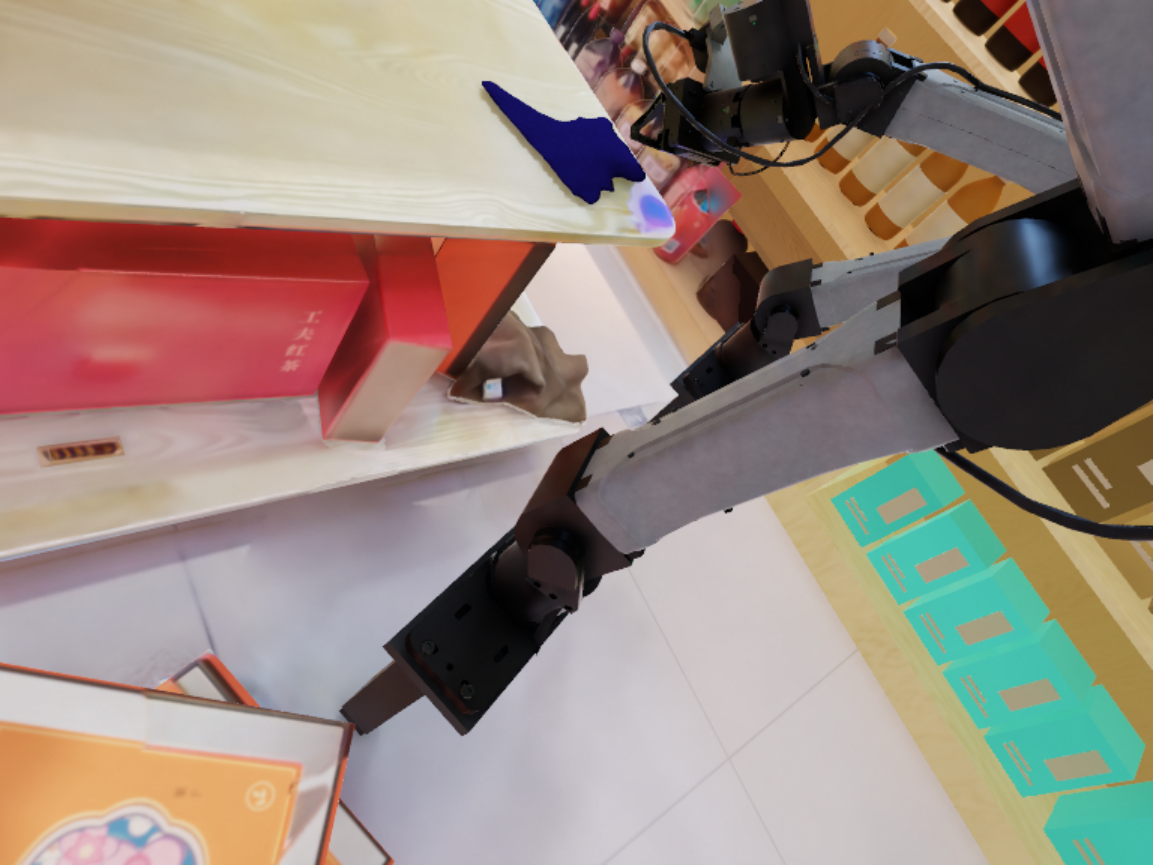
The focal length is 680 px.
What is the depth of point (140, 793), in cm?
47.3
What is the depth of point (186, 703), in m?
0.515
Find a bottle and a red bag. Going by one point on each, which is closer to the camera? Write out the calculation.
Bottle: at (897, 215), depth ≈ 127.3 cm
Red bag: at (698, 204), depth ≈ 147.4 cm
Comparison: 127.3 < 147.4
Answer: bottle
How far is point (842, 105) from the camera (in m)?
0.597
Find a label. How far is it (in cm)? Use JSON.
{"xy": [95, 445], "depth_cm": 66.4}
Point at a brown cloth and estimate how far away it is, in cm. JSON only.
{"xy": [529, 383], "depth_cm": 99.5}
